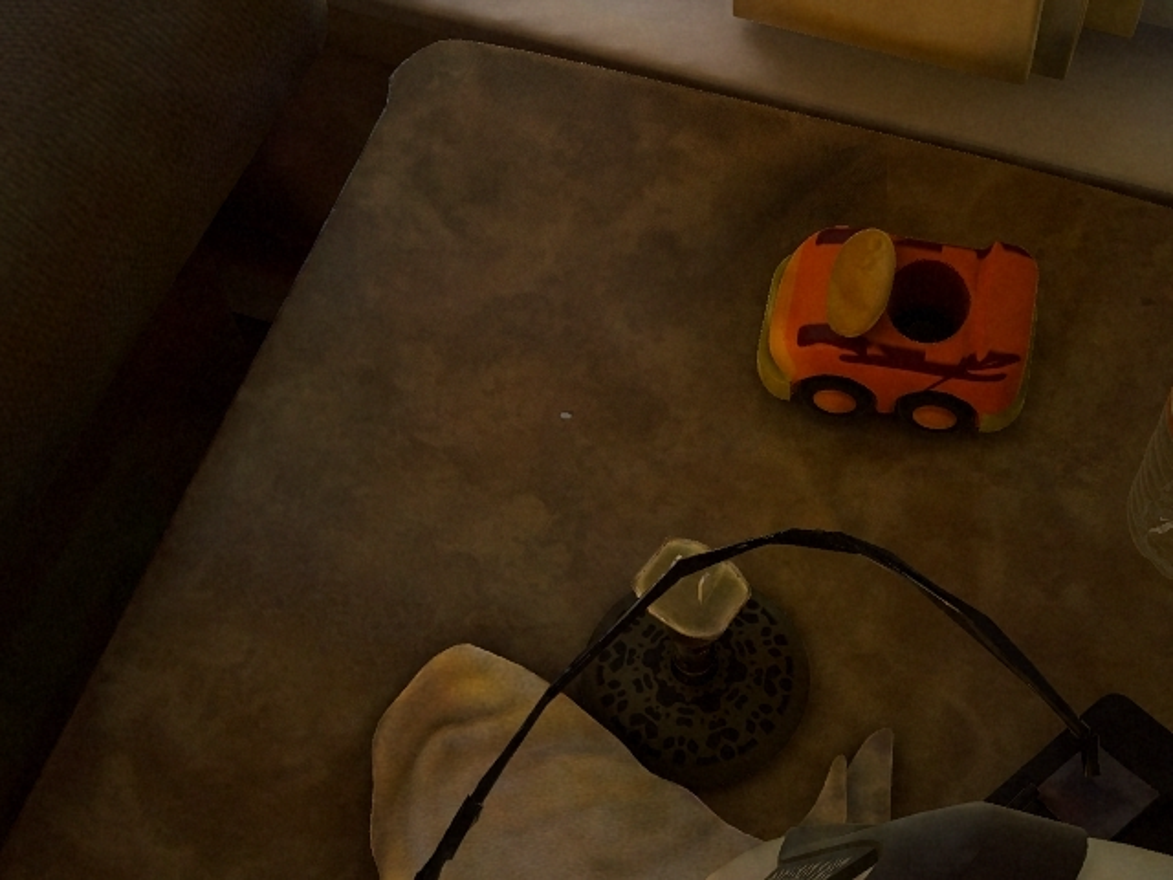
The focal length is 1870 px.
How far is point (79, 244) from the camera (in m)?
0.779
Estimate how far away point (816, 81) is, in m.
0.998
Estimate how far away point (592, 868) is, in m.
0.685
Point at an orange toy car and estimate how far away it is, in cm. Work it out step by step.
Position in the image: (875, 336)
Edge pixels: (764, 315), (1033, 344)
Span in the image = sqrt((1033 - 764)**2 + (344 - 315)**2) = 271 px
Actual span ~ 12.1 cm
Distance = focal length * actual span / span in the image = 1870 * 12.1 / 271 = 83.5 cm
